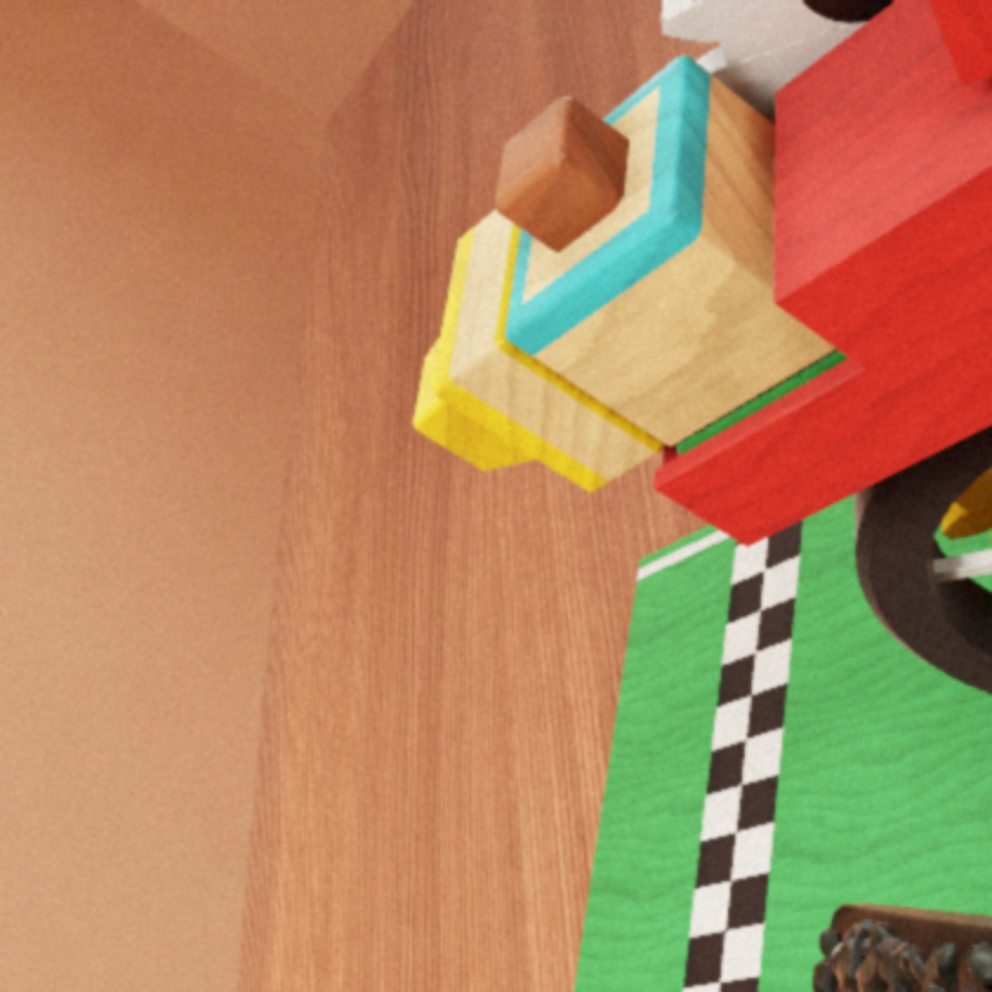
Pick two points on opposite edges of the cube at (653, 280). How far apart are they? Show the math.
Real span ≈ 4.5 cm
Edges: (608, 113), (695, 433)
Span in pixels = sqrt((695 - 608)^2 + (433 - 113)^2) = 332 px
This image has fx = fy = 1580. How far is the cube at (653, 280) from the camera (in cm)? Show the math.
Distance = focal length * real span / span in pixels = 1580 * 4.5 / 332 = 21.4 cm
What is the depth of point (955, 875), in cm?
32.0
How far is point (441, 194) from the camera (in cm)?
79.4
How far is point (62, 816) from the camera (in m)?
0.594
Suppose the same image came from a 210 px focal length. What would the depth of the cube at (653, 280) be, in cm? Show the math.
Distance = focal length * real span / span in pixels = 210 * 4.5 / 332 = 2.8 cm
